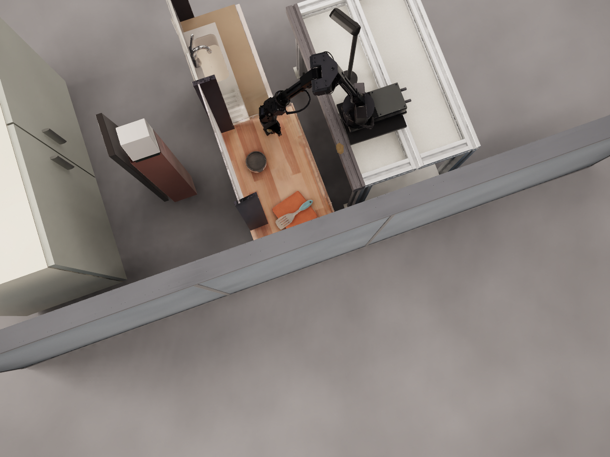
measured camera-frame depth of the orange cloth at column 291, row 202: 1.83 m
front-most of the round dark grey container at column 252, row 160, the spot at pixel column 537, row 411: the round dark grey container at column 252, row 160
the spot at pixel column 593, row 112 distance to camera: 2.44 m
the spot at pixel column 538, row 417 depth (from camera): 2.24 m
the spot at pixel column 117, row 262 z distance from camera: 2.23 m
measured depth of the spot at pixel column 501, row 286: 2.32 m
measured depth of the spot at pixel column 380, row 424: 2.24 m
